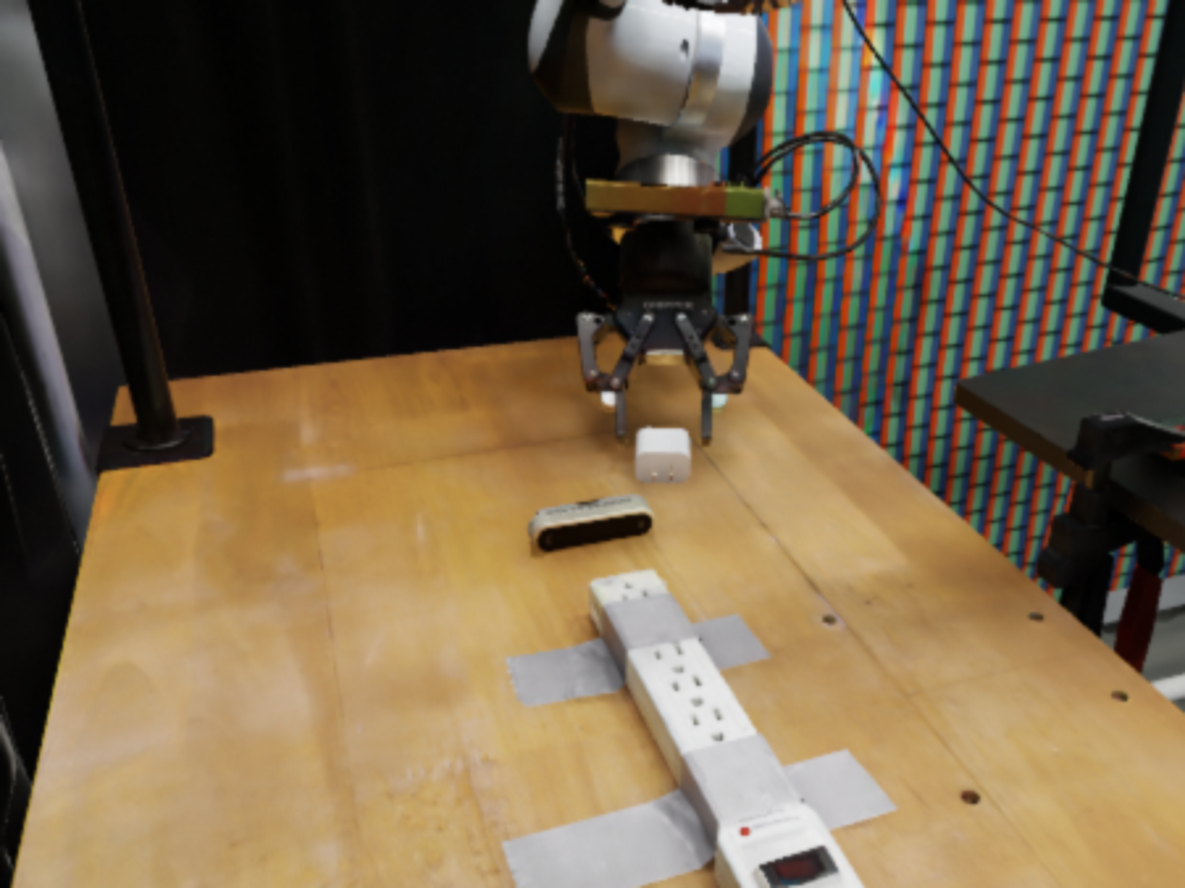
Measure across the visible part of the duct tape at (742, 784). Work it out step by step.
Physical size ≈ 18.5 cm
Edge pixels: (510, 864), (855, 762)
Size in the image = √((855 - 510)² + (864 - 762)²) = 360 px
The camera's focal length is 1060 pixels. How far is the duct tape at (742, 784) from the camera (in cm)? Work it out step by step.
Depth = focal length × physical size / size in the image = 1060 × 18.5 / 360 = 54.5 cm
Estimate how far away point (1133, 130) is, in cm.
139.6
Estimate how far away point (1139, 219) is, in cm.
106.8
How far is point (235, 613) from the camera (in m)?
0.665
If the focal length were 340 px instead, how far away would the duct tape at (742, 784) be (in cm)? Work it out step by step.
Depth = focal length × physical size / size in the image = 340 × 18.5 / 360 = 17.5 cm
